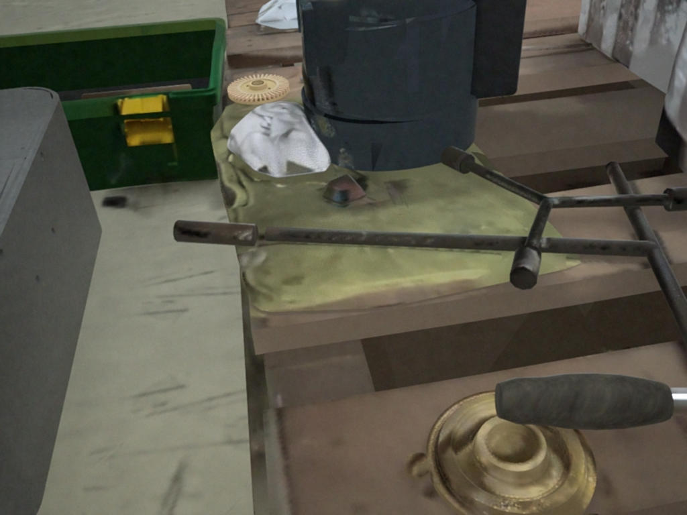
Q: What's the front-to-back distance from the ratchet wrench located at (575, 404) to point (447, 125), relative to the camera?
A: About 8.5 in.
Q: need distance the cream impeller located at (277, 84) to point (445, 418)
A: About 16.9 in.
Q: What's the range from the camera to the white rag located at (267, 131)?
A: Depth: 21.0 in.
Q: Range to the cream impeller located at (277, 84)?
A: Around 26.3 in.
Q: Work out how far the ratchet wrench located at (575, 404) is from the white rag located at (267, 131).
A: ~12.8 in
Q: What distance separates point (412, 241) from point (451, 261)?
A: It's about 1.1 in.
